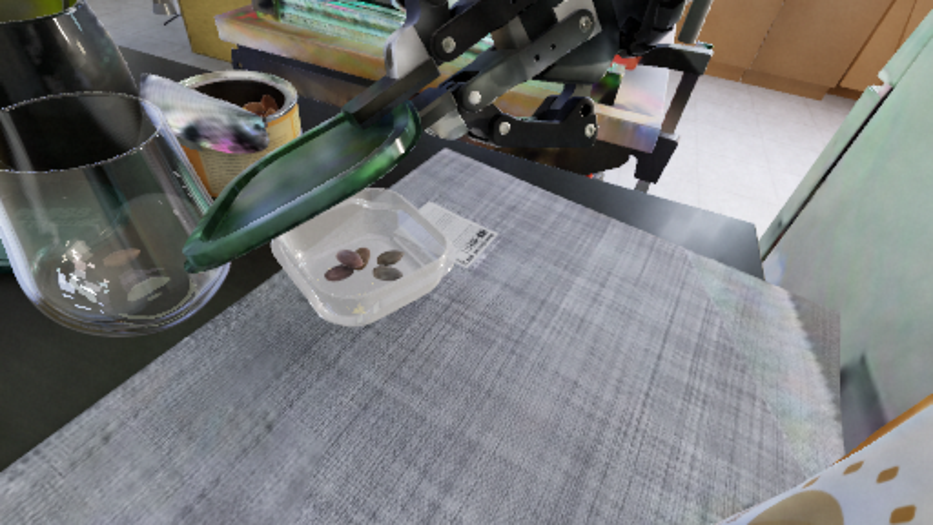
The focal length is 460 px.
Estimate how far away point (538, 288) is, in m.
0.305
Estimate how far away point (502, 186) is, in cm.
38.6
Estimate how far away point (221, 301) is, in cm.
27.1
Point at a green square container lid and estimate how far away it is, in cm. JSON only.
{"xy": [214, 243], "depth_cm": 14.8}
